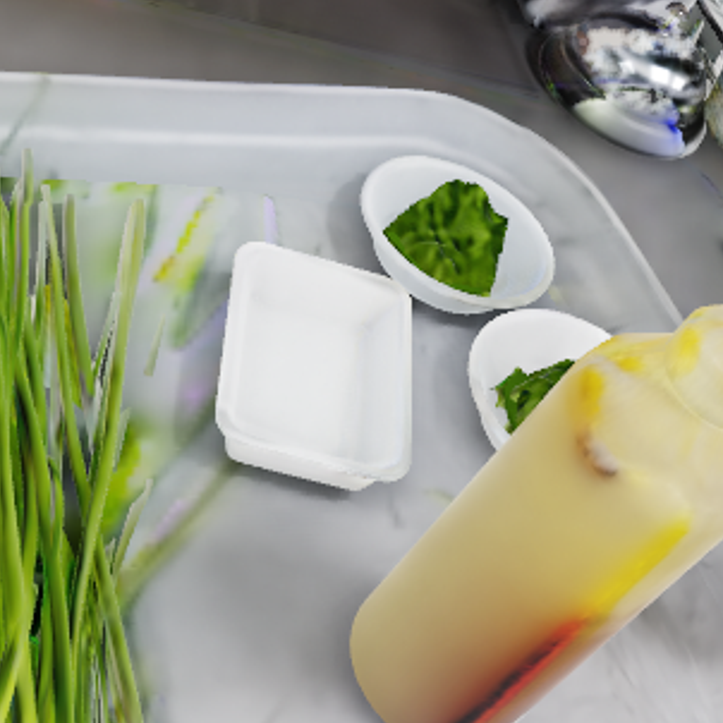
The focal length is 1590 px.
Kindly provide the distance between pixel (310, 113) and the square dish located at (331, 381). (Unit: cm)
11.5 cm
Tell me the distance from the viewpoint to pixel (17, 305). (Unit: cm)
47.1 cm
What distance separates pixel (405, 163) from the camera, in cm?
58.2 cm
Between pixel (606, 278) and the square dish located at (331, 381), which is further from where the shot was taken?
pixel (606, 278)
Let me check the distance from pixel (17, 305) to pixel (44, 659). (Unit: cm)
12.1 cm
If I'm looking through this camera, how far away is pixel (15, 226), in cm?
49.4 cm
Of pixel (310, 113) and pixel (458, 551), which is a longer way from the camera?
pixel (310, 113)
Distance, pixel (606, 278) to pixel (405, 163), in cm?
8.5 cm
